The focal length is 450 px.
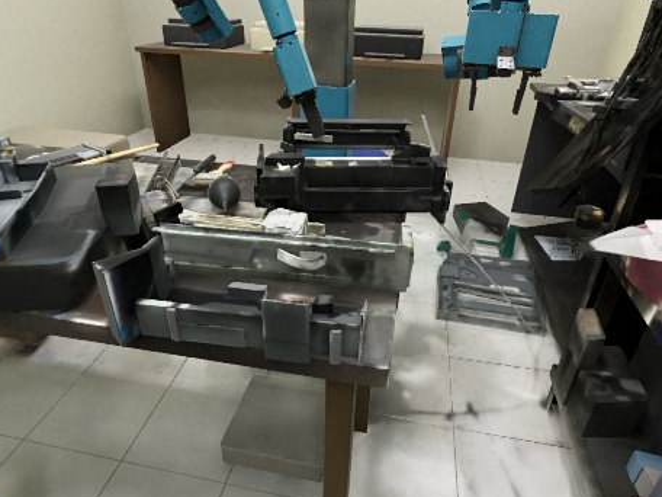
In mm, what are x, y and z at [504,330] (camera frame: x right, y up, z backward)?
(648, -306, -1664)

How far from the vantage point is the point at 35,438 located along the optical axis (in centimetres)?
123.4

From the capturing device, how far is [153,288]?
546 millimetres

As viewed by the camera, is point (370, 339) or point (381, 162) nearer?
point (370, 339)

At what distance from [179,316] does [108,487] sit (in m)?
0.878

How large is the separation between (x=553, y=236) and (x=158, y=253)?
1.928 m

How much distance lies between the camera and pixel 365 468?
46.44 inches

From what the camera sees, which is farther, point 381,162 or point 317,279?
point 381,162

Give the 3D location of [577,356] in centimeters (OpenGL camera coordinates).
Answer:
(61.1, -26.8, -110.6)

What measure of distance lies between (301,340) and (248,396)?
87.3cm

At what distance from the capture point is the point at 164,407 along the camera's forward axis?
1330mm

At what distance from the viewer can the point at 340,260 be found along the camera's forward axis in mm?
612

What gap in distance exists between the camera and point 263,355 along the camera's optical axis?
20.72 inches

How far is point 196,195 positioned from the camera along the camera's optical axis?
88.9 centimetres

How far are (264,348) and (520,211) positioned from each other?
7.679ft

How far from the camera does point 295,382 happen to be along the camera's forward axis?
132.0 cm

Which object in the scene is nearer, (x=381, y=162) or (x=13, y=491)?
(x=381, y=162)
